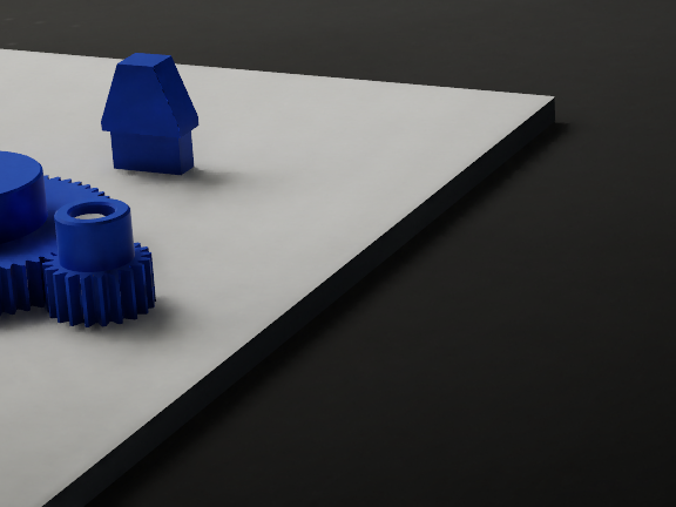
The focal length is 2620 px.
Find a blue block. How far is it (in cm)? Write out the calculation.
Position in the image: (153, 92)
Endpoints: (145, 171), (157, 54)
Span in pixels = √((157 - 145)² + (171 - 54)²) = 118 px
Physical span ≈ 2.8 cm
Distance = focal length · physical span / span in pixels = 2620 · 2.8 / 118 = 62.2 cm
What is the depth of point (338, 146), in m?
0.618
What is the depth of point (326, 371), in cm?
51.0
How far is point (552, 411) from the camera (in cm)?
48.5
